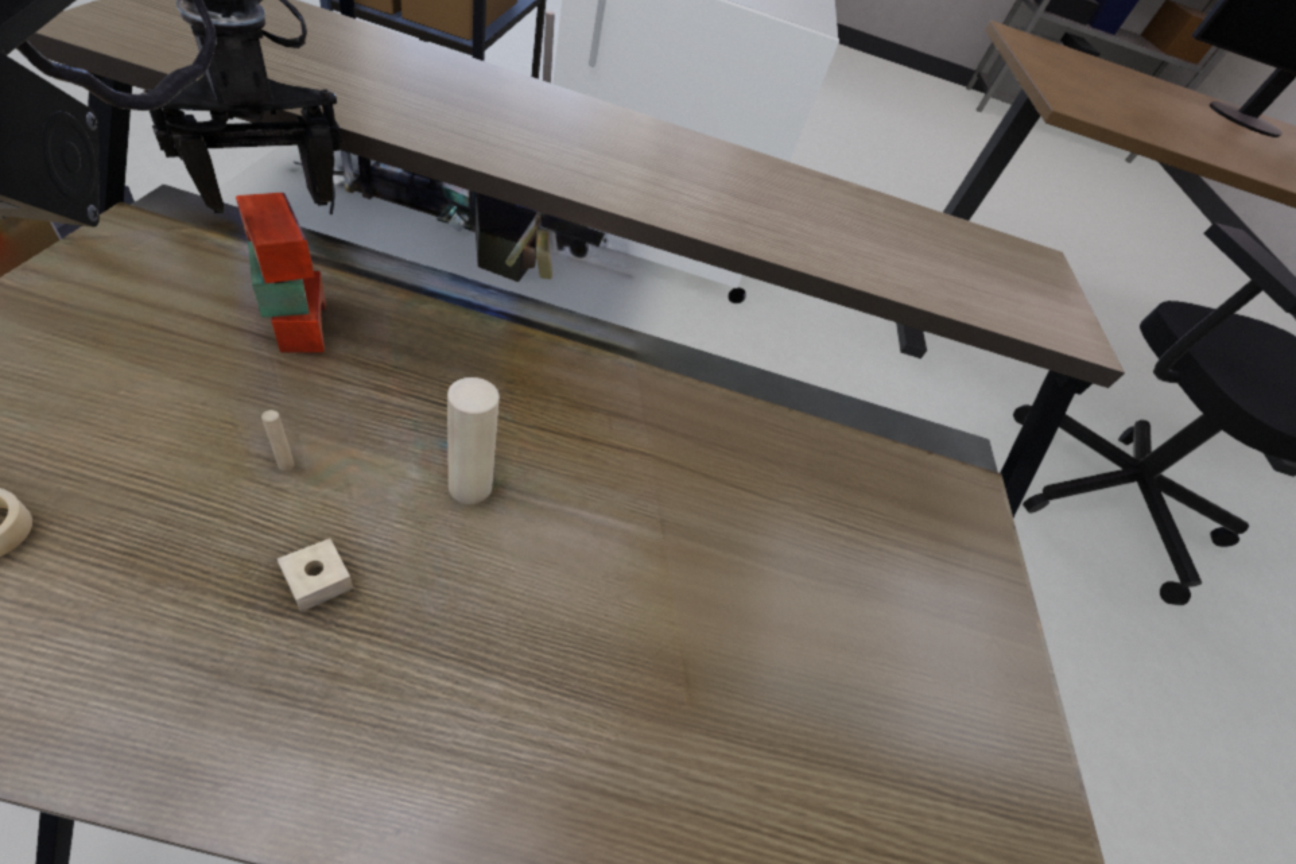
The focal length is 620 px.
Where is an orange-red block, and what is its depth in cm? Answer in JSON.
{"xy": [267, 219], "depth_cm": 41.6}
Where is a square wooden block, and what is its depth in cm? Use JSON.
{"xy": [310, 593], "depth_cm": 34.1}
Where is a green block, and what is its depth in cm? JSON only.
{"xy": [294, 305], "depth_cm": 44.0}
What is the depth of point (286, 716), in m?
0.315
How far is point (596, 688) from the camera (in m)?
0.360
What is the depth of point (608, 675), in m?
0.366
